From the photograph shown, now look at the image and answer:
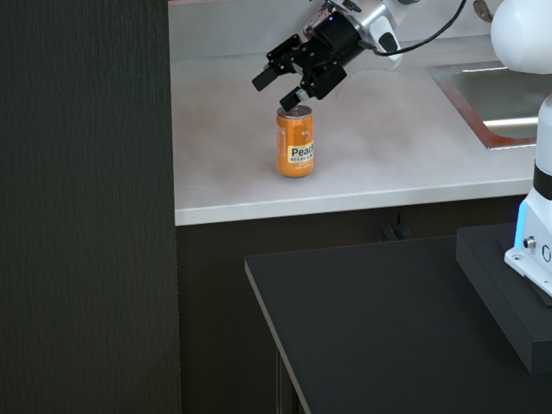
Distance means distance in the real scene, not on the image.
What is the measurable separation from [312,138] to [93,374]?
479 mm

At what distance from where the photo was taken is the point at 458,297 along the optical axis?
103.26 inches

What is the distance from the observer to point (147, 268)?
8.923 feet

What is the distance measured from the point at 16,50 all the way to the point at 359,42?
0.542 metres

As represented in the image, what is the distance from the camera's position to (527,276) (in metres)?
2.555

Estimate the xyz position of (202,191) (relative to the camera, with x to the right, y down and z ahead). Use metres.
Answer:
(-0.110, -0.023, 2.823)

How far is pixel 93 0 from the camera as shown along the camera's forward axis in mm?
2532

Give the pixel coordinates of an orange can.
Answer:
(300, 158)

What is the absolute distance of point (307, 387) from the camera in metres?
2.407

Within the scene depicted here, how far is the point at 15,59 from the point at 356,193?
0.572 m

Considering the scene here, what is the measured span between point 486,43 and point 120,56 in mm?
1003

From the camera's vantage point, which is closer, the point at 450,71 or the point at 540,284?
the point at 540,284

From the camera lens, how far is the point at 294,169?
9.338ft

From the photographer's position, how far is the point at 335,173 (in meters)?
2.878

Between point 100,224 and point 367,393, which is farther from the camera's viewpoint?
point 100,224

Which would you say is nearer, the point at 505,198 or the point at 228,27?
the point at 505,198

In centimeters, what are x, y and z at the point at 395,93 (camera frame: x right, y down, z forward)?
(20.0, -18.9, 316.7)

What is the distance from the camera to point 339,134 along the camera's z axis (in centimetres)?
301.5
